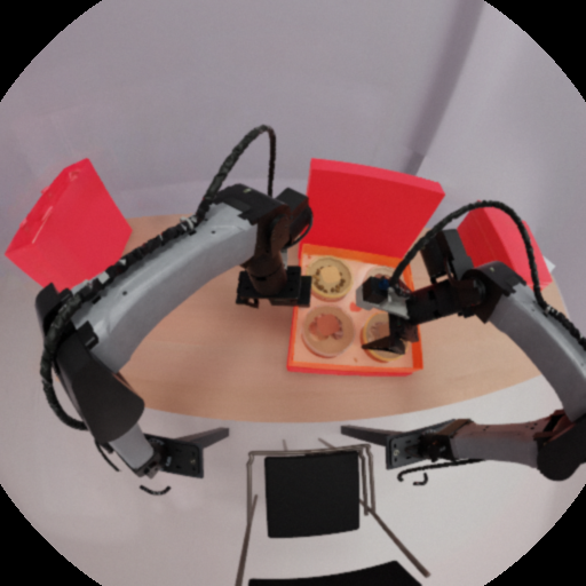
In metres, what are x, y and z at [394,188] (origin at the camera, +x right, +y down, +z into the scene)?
(0.202, -0.209, 0.421)

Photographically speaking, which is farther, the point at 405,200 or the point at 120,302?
the point at 405,200

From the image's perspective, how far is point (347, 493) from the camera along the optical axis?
0.635 meters

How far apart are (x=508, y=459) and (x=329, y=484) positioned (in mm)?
662

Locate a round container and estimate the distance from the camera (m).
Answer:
(331, 330), 0.481 m

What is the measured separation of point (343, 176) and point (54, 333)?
1.531 ft

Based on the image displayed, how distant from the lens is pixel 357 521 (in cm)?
57.7

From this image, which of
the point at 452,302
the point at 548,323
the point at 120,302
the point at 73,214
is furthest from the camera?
the point at 73,214

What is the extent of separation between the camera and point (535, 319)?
16.9 cm

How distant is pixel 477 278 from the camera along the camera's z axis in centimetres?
23.7

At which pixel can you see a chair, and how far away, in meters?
[321,497], 0.628 meters

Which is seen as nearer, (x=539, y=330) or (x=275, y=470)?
(x=539, y=330)

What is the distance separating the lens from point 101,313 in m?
0.125

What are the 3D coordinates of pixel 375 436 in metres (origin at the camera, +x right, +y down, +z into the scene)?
(0.278, 0.481, 0.675)

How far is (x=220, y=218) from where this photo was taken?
0.683ft

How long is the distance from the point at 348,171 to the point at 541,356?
42.7 cm

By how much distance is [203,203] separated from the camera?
0.190 meters

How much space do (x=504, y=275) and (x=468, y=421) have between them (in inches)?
11.78

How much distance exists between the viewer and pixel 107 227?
53.4 cm
